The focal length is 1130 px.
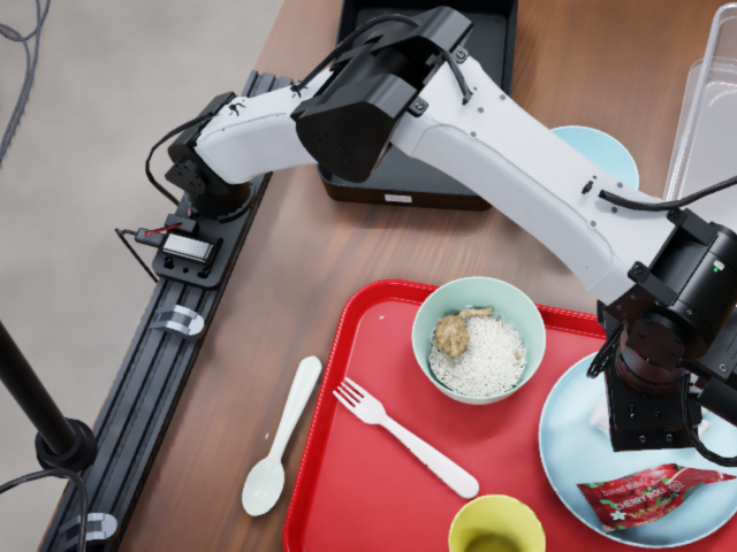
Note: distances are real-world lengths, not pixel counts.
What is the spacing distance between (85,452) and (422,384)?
31.0cm

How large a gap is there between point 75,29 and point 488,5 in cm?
126.9

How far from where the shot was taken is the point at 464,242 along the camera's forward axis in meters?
1.118

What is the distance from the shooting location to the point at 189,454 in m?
1.033

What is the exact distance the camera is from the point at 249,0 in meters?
2.270

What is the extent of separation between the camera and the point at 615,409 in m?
0.867

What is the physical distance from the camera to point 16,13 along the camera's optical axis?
2290mm

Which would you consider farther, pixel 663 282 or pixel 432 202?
pixel 432 202

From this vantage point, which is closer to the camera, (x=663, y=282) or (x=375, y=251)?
(x=663, y=282)

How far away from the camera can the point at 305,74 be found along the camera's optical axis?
122.4cm

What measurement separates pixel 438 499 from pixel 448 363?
0.124 metres

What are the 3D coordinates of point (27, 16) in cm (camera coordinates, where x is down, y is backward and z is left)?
(-52.5, -228.4, 69.0)

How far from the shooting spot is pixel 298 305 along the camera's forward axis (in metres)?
1.097

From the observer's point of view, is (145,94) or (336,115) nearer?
(336,115)

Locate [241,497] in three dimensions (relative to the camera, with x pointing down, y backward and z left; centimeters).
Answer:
(19.8, -101.2, 11.4)

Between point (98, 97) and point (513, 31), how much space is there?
1207 mm

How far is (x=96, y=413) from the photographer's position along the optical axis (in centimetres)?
188.1

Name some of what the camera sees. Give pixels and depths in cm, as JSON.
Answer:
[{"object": "brown food waste", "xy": [448, 332], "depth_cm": 103.0}, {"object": "white fork", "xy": [366, 406], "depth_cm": 103.7}, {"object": "red snack wrapper", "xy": [617, 499], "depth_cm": 97.6}, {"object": "white spoon", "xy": [264, 484], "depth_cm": 101.3}, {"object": "light green bowl", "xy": [450, 301], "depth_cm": 105.7}]
